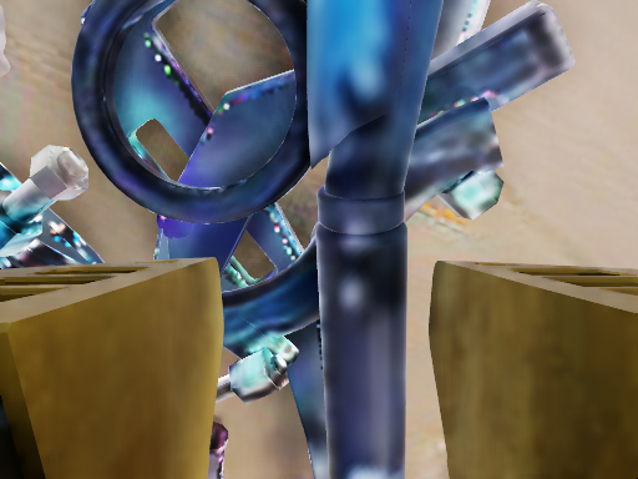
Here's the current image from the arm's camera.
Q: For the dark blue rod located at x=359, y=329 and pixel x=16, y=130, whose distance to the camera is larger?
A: Pixel x=16, y=130
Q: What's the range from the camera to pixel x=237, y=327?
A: Approx. 11.7 cm
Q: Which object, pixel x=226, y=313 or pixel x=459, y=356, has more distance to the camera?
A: Pixel x=226, y=313
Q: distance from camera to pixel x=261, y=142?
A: Approx. 10.9 cm
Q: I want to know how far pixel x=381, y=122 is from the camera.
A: Approx. 8.3 cm
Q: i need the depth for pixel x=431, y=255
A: Approx. 14.0 cm
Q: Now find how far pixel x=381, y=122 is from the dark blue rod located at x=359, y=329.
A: Approx. 3.5 cm
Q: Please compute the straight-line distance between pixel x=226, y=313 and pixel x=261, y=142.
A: Approx. 3.6 cm
